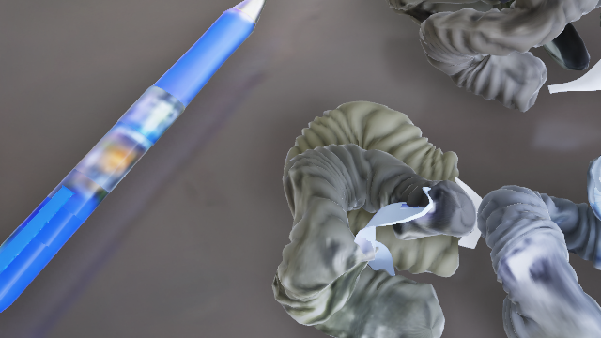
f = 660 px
Query: which one is more distant the spot at 214,58 or the spot at 518,328
Answer in a sentence.
Result: I think the spot at 214,58.
Query: How far is the blue pen near 135,142 from where the picture was taken? Tell me briefly.
Result: About 20.6 centimeters.
Query: I'd like the distance from the camera to the spot at 309,317. Tell me briefly.
Result: 16.1 centimeters from the camera.
Query: what depth is the spot at 321,129 at
Tell me briefly.
Result: Around 19.6 centimeters.
Query: what is distance of the spot at 348,238 to the camera
Tell me briefly.
Result: 15.2 centimeters from the camera.
Query: Is the spot at 137,157 at a shallower depth than the spot at 392,216? Return a boolean.
Result: False
Query: Estimate how far the spot at 137,157 lies from the blue pen near 135,142 in the physical scene. Tell me briefly.
Result: Somewhere around 0.5 centimeters.
Query: Calculate the distance from the spot at 321,129 to the spot at 518,328. Answer in a sentence.
Result: The distance is about 7.8 centimeters.
